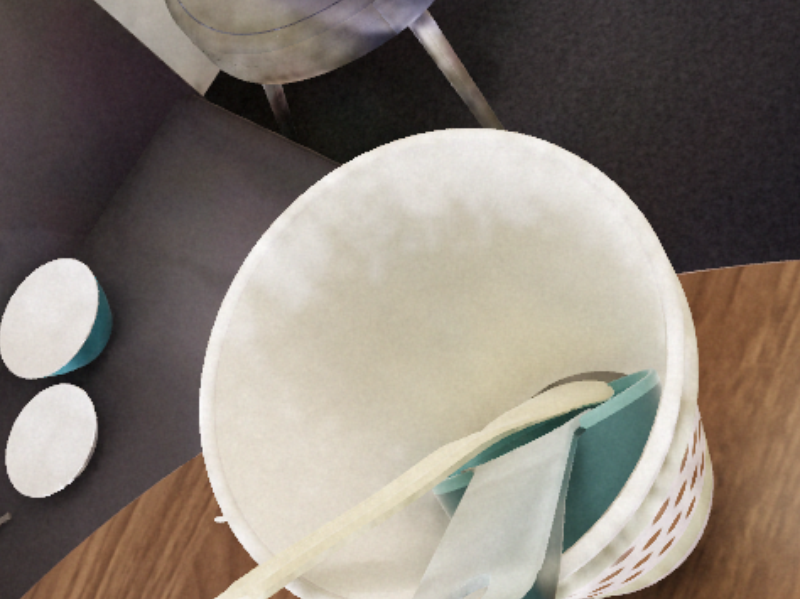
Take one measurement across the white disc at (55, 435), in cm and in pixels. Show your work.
Actual size ≈ 14.9 cm
Edges: (11, 480), (90, 401)
Size in the image = √((90 - 11)² + (480 - 401)²) = 112 px
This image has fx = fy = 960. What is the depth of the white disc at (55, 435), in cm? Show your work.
Depth = focal length × actual size / size in the image = 960 × 14.9 / 112 = 127.7 cm
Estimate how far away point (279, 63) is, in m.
1.359
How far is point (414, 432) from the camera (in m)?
0.234
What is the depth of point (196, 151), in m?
1.420
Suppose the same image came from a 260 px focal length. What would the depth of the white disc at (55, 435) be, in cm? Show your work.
Depth = focal length × actual size / size in the image = 260 × 14.9 / 112 = 34.6 cm
